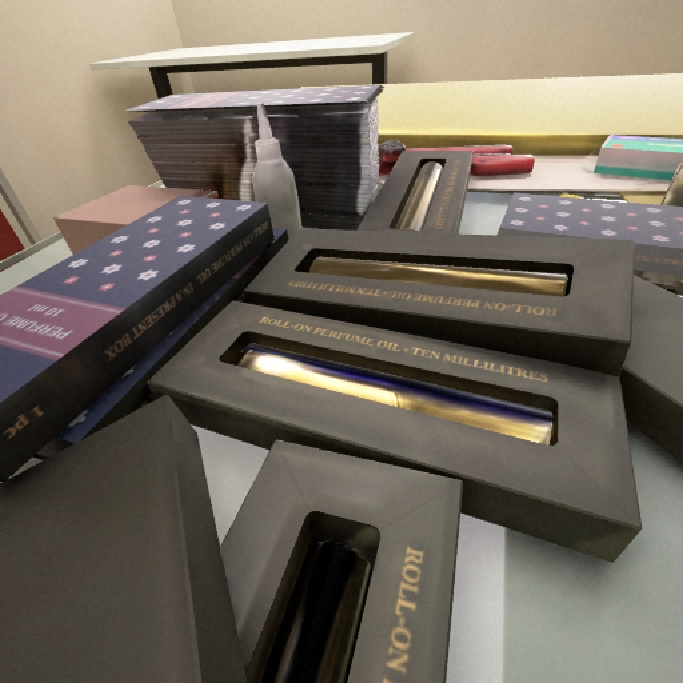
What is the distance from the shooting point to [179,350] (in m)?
0.170

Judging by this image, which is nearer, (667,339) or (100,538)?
(100,538)

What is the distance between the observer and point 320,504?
0.362 ft

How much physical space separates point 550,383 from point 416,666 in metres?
0.095

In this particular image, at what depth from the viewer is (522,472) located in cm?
11.3

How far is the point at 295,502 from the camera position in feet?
0.365

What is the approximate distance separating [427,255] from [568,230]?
0.349ft

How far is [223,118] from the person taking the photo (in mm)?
258

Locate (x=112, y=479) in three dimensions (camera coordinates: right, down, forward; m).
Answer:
(-0.062, 0.037, 0.108)

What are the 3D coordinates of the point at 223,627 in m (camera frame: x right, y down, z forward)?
(-0.024, 0.057, 0.081)

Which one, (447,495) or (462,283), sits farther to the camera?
(462,283)

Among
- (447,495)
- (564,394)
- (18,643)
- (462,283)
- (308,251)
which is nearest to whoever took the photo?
(18,643)

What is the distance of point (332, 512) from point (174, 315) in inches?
4.25

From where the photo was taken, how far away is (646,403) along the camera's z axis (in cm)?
13.8

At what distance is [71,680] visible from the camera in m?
0.069

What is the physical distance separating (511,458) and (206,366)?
11.3 cm

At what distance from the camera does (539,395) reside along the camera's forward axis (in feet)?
0.448

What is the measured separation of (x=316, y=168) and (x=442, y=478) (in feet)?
0.714

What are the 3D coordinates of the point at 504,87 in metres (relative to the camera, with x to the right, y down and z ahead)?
(0.228, -0.354, 0.562)

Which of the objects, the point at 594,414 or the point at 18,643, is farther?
the point at 594,414

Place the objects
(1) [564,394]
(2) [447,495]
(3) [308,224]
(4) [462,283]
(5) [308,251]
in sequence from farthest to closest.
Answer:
(3) [308,224] → (5) [308,251] → (4) [462,283] → (1) [564,394] → (2) [447,495]

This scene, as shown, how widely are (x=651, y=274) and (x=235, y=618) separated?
0.235 metres

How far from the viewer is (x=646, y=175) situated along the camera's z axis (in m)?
0.305
